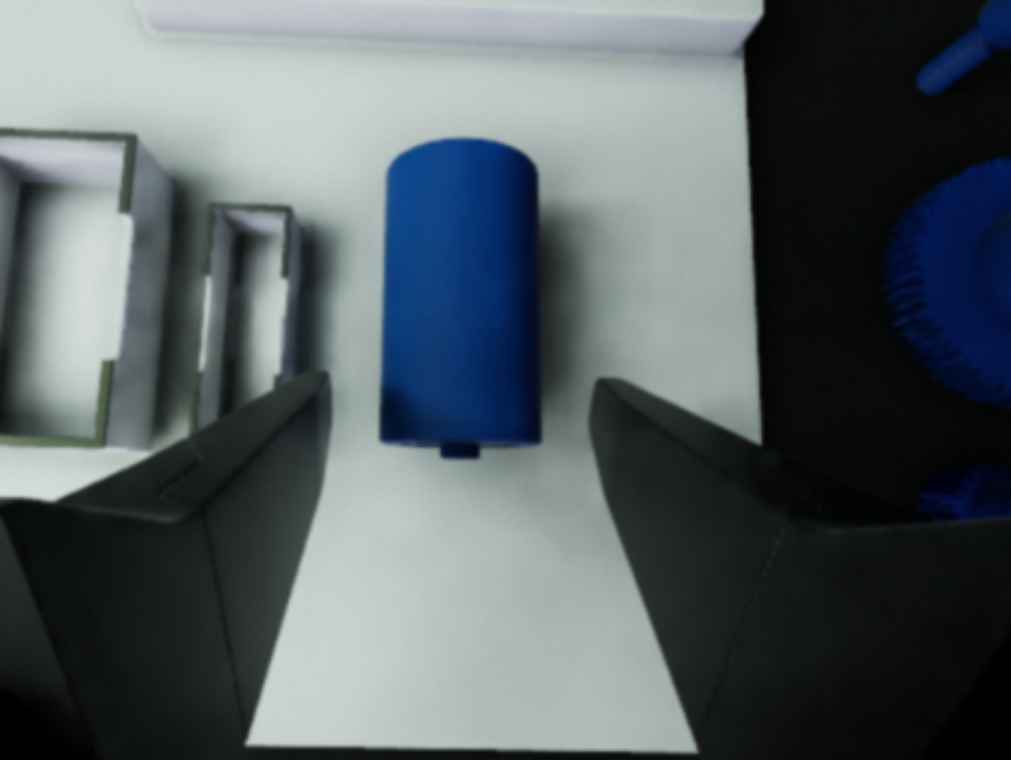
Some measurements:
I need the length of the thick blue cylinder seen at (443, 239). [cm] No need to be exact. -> 6 centimetres
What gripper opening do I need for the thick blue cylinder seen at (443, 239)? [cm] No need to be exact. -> 3 centimetres
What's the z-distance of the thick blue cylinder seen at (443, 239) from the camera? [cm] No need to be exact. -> 11 centimetres
